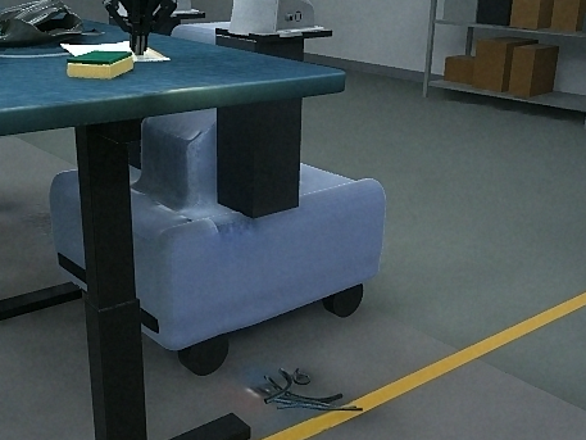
the point at <548, 299> or the point at <92, 353> in front: the point at <92, 353>
the point at <284, 42> distance from viewpoint: 162 cm
the point at <414, 273> camera distance: 239 cm
the point at <216, 344> distance to camera: 178 cm
the point at <216, 344>–the point at <284, 42> distance: 72 cm
